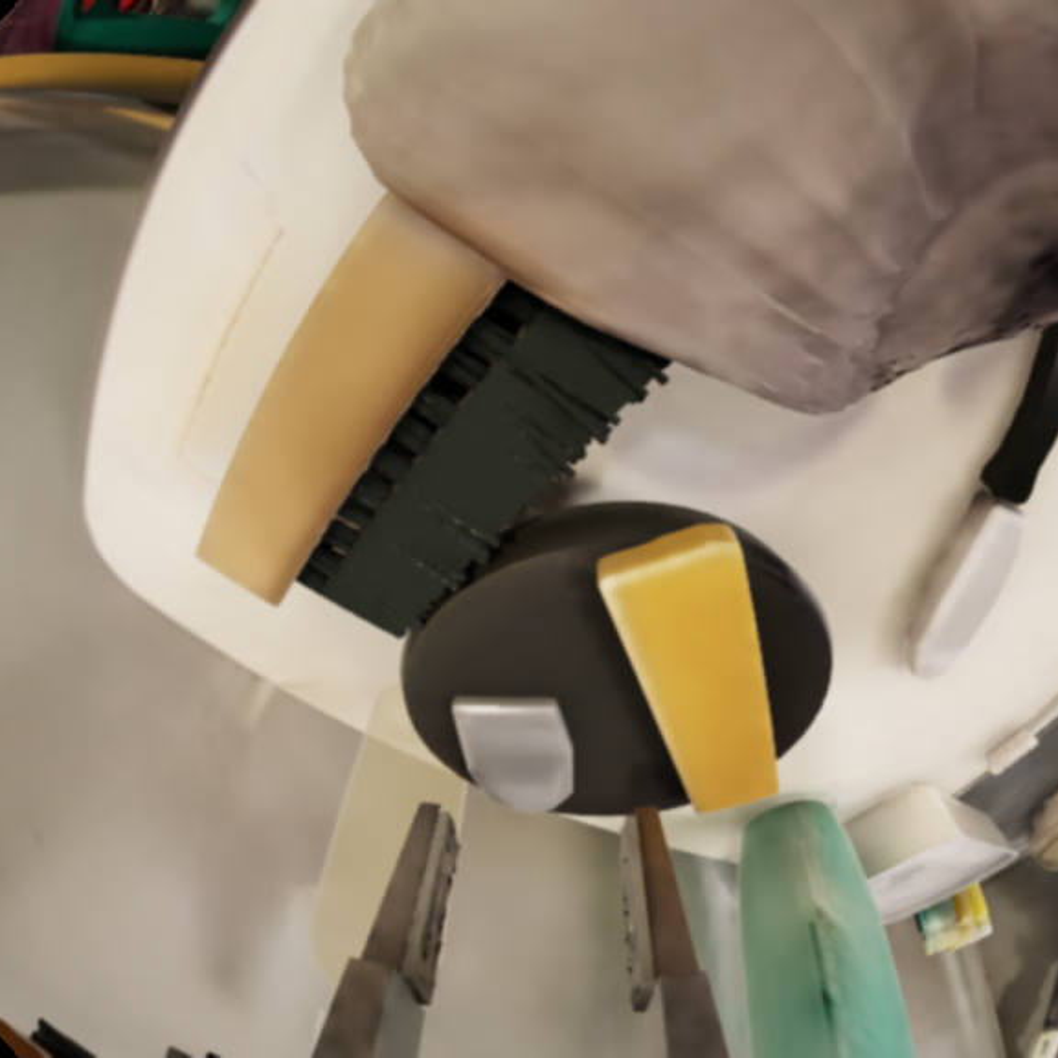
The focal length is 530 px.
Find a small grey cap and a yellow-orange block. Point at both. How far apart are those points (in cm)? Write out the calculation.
Small grey cap: at (520, 776), depth ≈ 11.7 cm
Yellow-orange block: at (728, 735), depth ≈ 10.3 cm
Offset across the image ≈ 4.8 cm
Depth offset = 11.7 − 10.3 = 1.4 cm
Distance = √(offset across the image² + depth offset²) = √(4.8² + 1.4²) = 5.0 cm
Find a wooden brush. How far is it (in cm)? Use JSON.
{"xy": [476, 403], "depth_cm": 6.9}
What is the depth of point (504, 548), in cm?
9.0
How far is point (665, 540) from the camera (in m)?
0.083
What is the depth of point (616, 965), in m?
0.168
